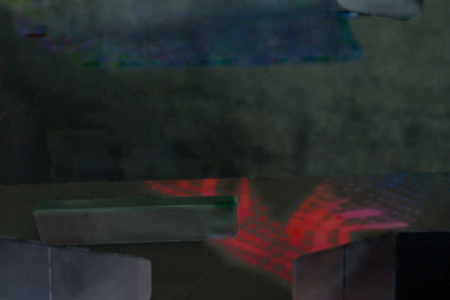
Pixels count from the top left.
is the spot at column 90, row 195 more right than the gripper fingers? nope
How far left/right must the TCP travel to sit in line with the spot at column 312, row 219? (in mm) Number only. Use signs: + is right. 41
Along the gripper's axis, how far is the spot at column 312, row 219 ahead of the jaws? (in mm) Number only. 119
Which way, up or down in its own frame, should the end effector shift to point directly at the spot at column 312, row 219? down
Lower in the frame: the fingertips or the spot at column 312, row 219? the fingertips
